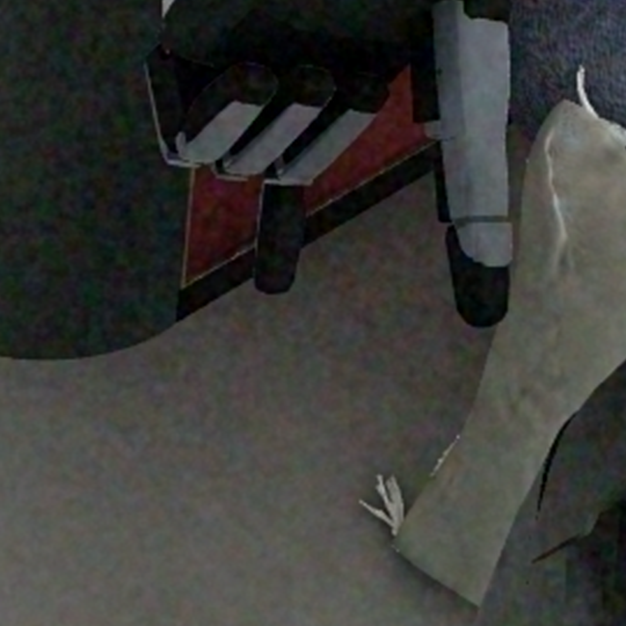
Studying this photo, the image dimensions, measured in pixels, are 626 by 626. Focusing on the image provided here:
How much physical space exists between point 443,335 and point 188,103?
0.74 meters

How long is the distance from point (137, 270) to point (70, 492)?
191mm

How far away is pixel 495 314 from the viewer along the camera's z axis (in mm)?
371

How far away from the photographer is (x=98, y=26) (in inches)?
30.14

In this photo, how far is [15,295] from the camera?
37.11 inches

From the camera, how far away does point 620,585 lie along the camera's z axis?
0.25 meters

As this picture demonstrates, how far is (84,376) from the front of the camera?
1000 millimetres

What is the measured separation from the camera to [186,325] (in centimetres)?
105.7

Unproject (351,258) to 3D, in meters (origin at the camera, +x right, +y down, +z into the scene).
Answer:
(0.037, -0.054, 1.148)

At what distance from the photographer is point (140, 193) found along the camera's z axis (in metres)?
0.90

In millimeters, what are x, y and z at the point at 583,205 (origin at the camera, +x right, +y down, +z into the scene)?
(157, -63, 690)

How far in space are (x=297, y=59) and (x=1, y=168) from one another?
50.8 cm

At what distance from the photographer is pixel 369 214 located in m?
1.20

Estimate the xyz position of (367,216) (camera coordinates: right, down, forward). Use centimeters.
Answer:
(5.5, -9.9, 119.2)

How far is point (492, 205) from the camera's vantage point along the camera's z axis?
36.9cm
